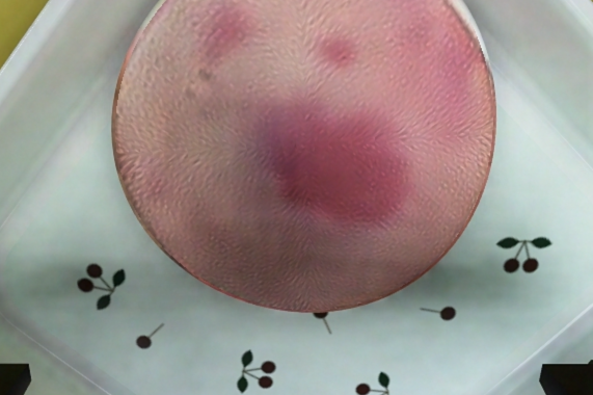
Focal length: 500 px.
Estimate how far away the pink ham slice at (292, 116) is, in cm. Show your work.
True size ≈ 8.4 cm
Opposite edges: (111, 116), (496, 116)
Size in the image = 496 - 111 = 385 px
Distance = focal length * true size / size in the image = 500 * 8.4 / 385 = 10.9 cm
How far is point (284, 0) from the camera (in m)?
0.101
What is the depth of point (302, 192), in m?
0.114
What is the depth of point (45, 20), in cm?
9.0
